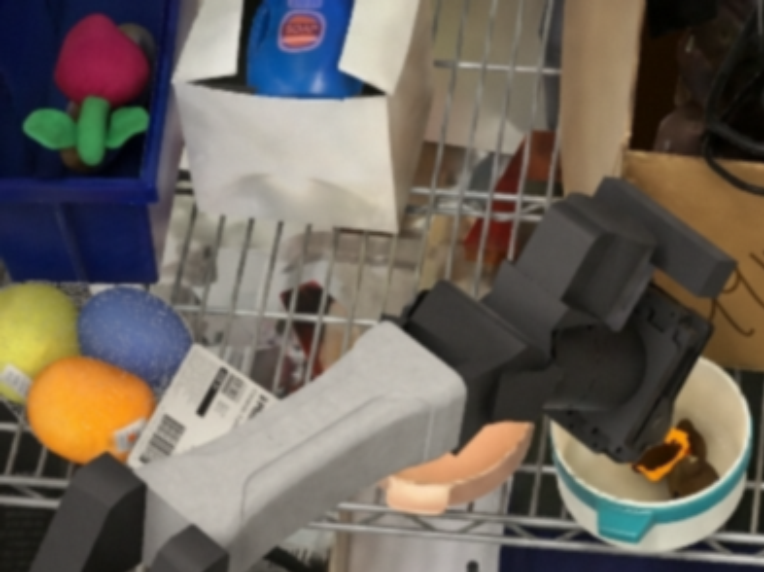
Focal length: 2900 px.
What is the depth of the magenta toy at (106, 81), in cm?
194.9
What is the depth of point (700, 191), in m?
1.743
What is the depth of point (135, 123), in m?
1.906
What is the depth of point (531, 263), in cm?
158.6
